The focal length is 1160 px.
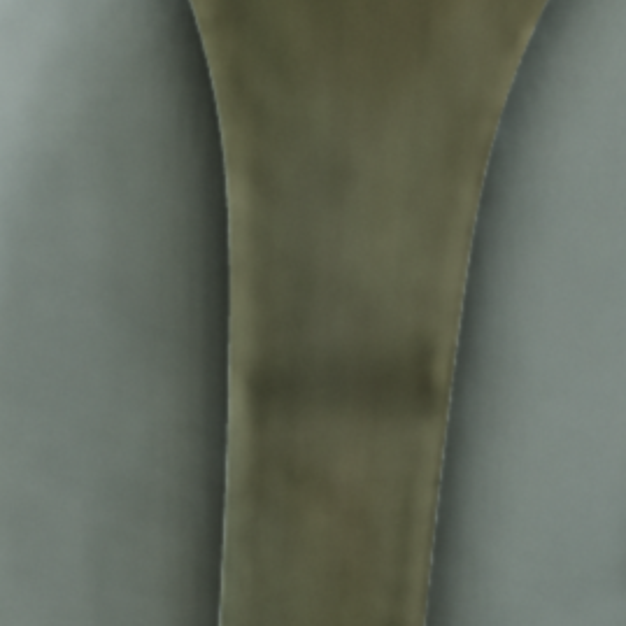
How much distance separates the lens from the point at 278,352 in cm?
10.5

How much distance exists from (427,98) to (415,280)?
0.02 metres

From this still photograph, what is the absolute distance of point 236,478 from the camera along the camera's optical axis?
111mm

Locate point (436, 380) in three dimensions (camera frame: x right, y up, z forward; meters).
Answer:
(0.011, -0.006, 0.107)

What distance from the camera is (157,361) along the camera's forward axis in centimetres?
11.5

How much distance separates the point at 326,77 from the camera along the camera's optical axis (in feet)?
0.31

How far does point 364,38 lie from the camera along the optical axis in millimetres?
94

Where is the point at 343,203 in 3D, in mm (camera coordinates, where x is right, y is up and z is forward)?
(2, 9, 100)

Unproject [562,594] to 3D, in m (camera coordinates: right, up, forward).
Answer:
(0.028, -0.032, 0.131)

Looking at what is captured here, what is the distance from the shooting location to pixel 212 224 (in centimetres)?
10.8

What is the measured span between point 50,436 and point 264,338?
0.03 meters

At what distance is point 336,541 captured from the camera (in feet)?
0.38

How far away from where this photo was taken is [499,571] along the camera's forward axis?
12.9 cm

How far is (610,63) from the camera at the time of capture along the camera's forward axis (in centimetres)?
10.4
